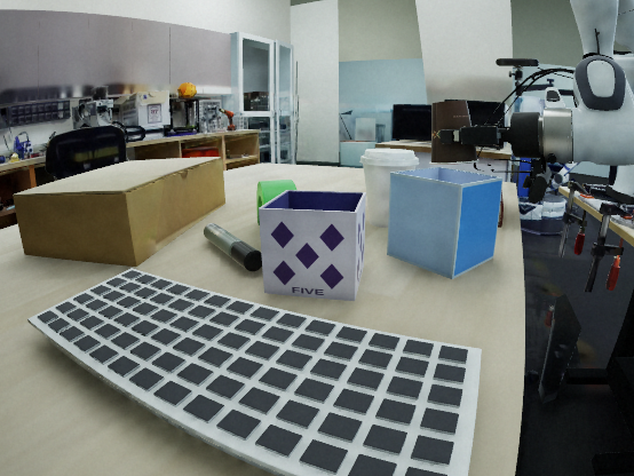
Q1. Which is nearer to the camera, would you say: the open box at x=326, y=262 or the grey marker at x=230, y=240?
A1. The open box

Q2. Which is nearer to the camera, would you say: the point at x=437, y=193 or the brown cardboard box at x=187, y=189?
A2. The point at x=437, y=193

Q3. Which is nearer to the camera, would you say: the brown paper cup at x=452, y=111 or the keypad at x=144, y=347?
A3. The keypad

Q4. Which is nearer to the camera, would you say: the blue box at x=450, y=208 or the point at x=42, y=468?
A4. The point at x=42, y=468

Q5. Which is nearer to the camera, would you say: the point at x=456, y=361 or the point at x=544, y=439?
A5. The point at x=456, y=361

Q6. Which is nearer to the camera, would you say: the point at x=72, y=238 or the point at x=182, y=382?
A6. The point at x=182, y=382

